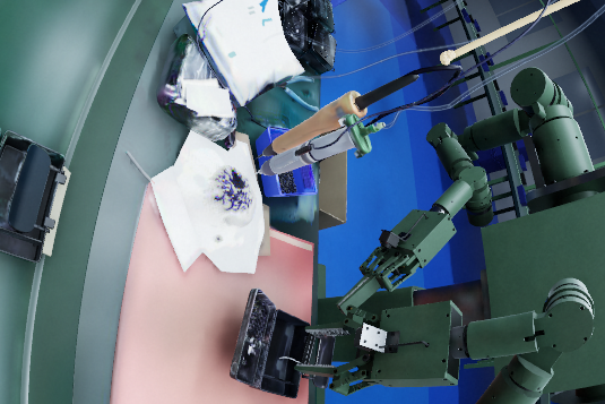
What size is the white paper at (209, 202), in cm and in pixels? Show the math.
Actual span: about 20.7 cm
Edge pixels: (189, 130), (229, 271)
Apparent span = sqrt((229 - 189)^2 + (271 - 130)^2) = 147 px
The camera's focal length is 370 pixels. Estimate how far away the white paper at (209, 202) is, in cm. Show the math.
Distance = focal length * actual span / apparent span = 370 * 20.7 / 147 = 52.1 cm
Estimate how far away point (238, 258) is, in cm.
50.7
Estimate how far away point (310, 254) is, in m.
0.65
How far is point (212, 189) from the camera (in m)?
0.48
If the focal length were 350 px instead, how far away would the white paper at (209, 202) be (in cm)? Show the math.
Distance = focal length * actual span / apparent span = 350 * 20.7 / 147 = 49.3 cm
